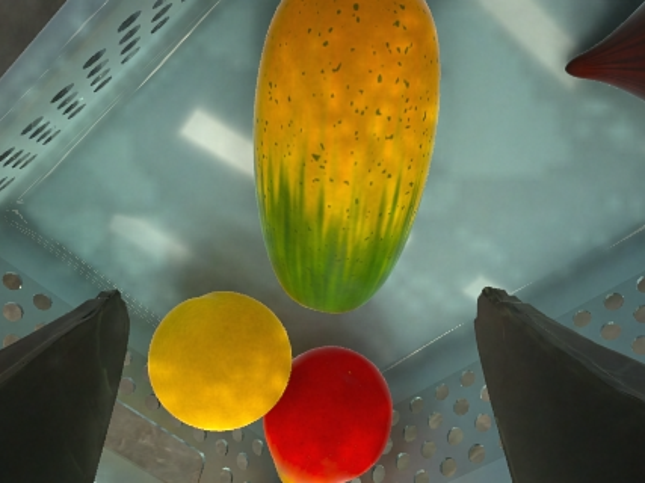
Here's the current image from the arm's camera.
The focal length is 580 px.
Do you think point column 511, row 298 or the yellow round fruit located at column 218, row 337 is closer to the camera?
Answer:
point column 511, row 298
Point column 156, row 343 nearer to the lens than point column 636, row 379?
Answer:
no
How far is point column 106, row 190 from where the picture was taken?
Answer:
roughly 9.4 inches
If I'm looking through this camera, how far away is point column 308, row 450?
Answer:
roughly 9.6 inches
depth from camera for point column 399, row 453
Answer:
roughly 10.7 inches
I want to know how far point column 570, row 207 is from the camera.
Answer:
roughly 9.6 inches
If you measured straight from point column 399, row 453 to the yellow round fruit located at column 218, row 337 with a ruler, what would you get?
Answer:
roughly 4.4 inches
